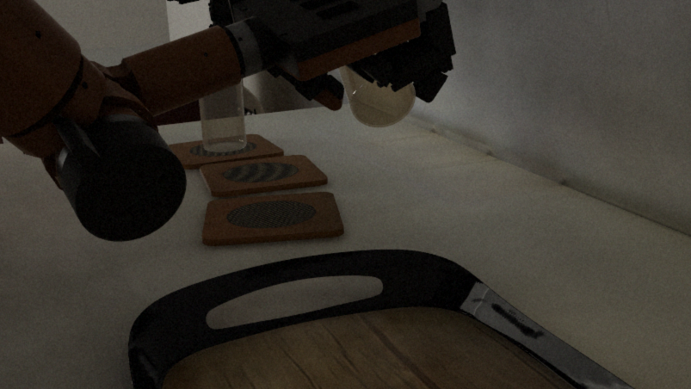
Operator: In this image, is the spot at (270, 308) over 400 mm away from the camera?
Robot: Yes.
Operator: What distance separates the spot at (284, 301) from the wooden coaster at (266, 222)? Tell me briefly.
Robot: Estimated: 203 mm.
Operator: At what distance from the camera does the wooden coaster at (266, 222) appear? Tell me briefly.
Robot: Depth: 932 mm.
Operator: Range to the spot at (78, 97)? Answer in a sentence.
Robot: That's 563 mm.
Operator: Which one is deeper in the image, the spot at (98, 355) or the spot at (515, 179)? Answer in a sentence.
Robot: That's the spot at (515, 179).
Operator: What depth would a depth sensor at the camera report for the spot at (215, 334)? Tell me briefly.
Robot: Somewhere near 662 mm.
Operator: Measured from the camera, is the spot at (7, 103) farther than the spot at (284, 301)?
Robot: No.
